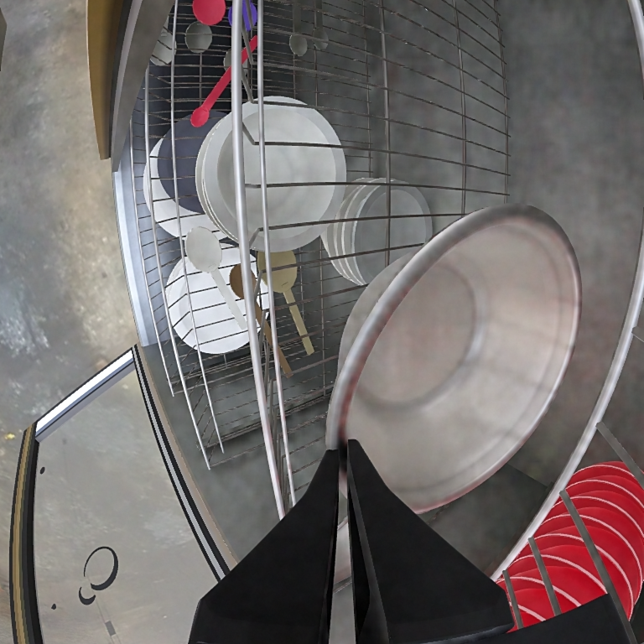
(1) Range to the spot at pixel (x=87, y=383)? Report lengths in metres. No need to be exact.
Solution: The spot at pixel (x=87, y=383) appears at a camera distance of 0.84 m.
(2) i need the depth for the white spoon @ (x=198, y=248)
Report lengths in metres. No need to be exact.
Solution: The z-distance from the camera to the white spoon @ (x=198, y=248) is 0.41 m.
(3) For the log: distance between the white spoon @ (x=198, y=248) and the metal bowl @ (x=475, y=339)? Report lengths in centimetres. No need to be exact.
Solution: Going straight from the white spoon @ (x=198, y=248) to the metal bowl @ (x=475, y=339) covers 36 cm.
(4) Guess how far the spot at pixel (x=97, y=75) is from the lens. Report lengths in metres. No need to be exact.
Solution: The camera is separated from the spot at pixel (x=97, y=75) by 0.21 m.
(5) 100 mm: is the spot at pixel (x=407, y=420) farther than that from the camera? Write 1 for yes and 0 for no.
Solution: 1
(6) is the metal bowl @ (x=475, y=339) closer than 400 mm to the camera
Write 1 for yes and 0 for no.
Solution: 1
